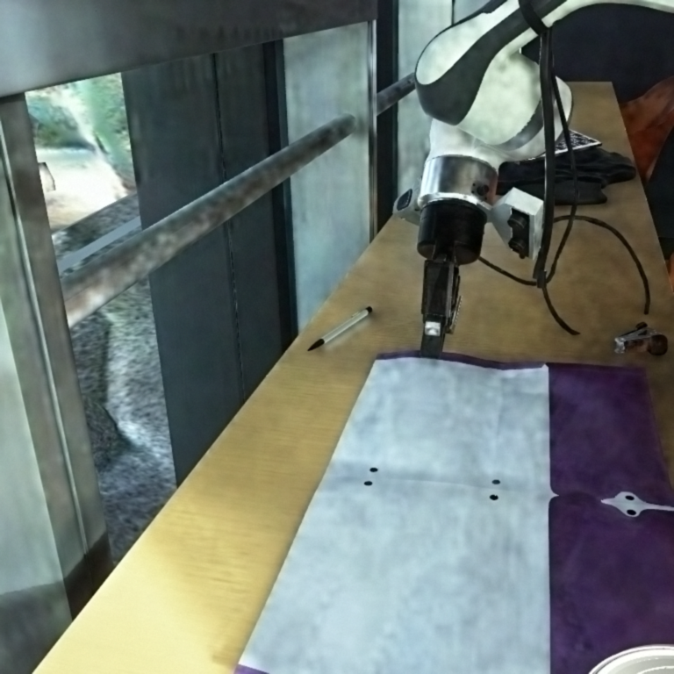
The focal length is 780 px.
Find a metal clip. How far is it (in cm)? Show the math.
Location: (656, 347)
Opposite edges: (617, 337), (667, 339)
Apparent size = √((667 - 617)² + (339 - 337)²) = 50 px
Physical size ≈ 5.4 cm
Distance = focal length × physical size / apparent size = 780 × 5.4 / 50 = 84.2 cm
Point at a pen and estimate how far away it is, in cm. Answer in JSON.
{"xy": [334, 333], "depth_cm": 95.3}
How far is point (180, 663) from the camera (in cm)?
50.2
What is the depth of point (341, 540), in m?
0.60
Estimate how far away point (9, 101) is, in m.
0.50
